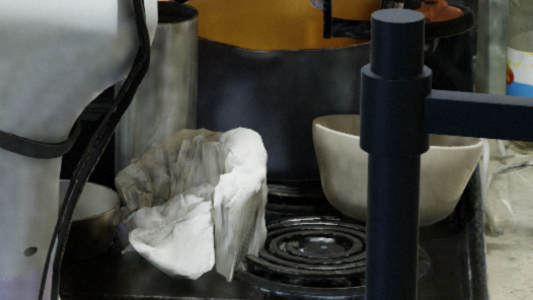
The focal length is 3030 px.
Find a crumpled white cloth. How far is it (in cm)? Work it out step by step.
Location: (201, 216)
Opposite edges: (123, 202), (265, 205)
Apparent size = sqrt((265 - 123)^2 + (205 - 202)^2) = 142 px
Physical size ≈ 13.2 cm
Depth = focal length * physical size / apparent size = 3030 * 13.2 / 142 = 281.7 cm
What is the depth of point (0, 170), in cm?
216.6
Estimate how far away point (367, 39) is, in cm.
270.5
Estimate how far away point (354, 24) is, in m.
2.703
